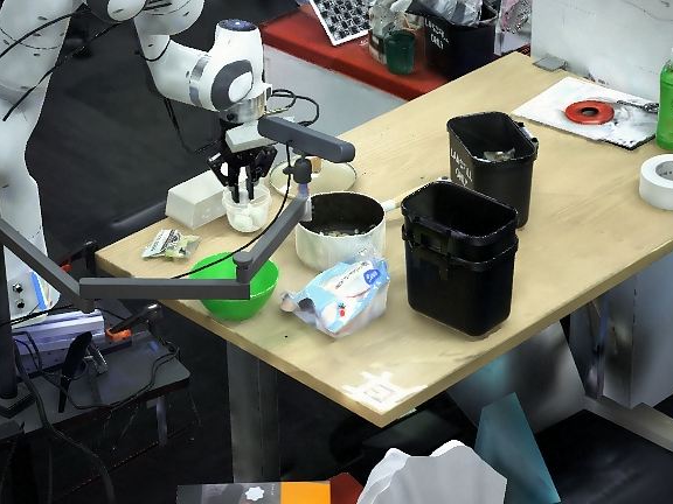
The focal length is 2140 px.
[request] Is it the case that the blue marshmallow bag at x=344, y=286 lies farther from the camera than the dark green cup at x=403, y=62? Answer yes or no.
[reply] no
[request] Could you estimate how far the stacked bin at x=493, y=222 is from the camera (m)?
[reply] 3.63 meters
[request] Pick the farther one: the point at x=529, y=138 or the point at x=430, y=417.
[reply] the point at x=430, y=417
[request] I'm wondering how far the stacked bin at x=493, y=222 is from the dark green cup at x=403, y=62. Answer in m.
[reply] 1.31 meters
